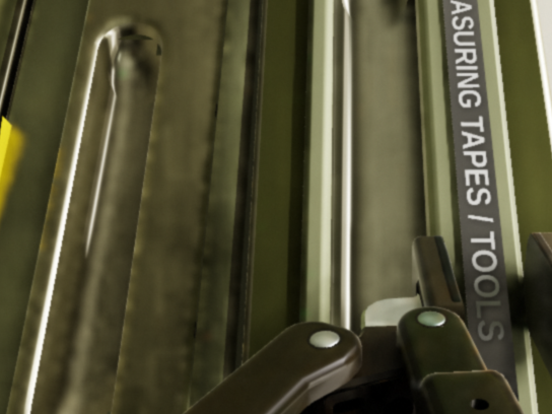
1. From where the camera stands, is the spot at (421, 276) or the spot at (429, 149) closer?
The spot at (421, 276)
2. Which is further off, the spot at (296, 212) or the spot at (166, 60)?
The spot at (166, 60)
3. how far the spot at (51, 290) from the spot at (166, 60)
90 mm
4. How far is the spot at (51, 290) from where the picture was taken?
221 mm
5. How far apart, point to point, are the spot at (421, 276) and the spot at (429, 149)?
52 mm
